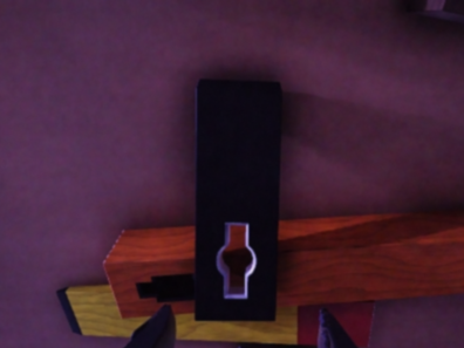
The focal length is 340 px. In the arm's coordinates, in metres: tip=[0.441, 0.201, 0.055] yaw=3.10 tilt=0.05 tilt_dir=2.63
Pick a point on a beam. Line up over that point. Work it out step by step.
Beam: at (459, 261)
Where the gripper would land: (247, 306)
Offset right in the image ~ 0.076 m
Offset up in the image ~ 0.007 m
Image right, in the arm's axes = (cos(yaw), sin(yaw)) = (cos(3.10), sin(3.10)) = (-0.999, 0.042)
Image up, in the arm's axes = (-sin(yaw), cos(yaw)) = (-0.042, -0.999)
Move = offset right * image right + offset up * image up = 0.076 * (-0.999, 0.042) + 0.007 * (-0.042, -0.999) = (-0.076, -0.004) m
New position = tip + move = (0.441, 0.201) + (-0.076, -0.004) = (0.365, 0.197) m
Distance to move = sqrt((-0.076)**2 + (-0.004)**2) = 0.076 m
Already lined up (within 0.02 m)? 0.076 >= 0.02, so no
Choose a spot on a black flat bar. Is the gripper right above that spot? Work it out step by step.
Black flat bar: at (226, 144)
Where the gripper would land: (247, 306)
Offset right in the image ~ -0.007 m
Offset up in the image ~ 0.049 m
Image right, in the arm's axes = (cos(yaw), sin(yaw)) = (cos(3.10), sin(3.10)) = (-0.999, 0.042)
Image up, in the arm's axes = (-sin(yaw), cos(yaw)) = (-0.042, -0.999)
Move = offset right * image right + offset up * image up = -0.007 * (-0.999, 0.042) + 0.049 * (-0.042, -0.999) = (0.005, -0.049) m
New position = tip + move = (0.441, 0.201) + (0.005, -0.049) = (0.446, 0.152) m
Distance to move = sqrt(0.005**2 + (-0.049)**2) = 0.049 m
Lined up (within 0.02 m)? 0.049 >= 0.02, so no
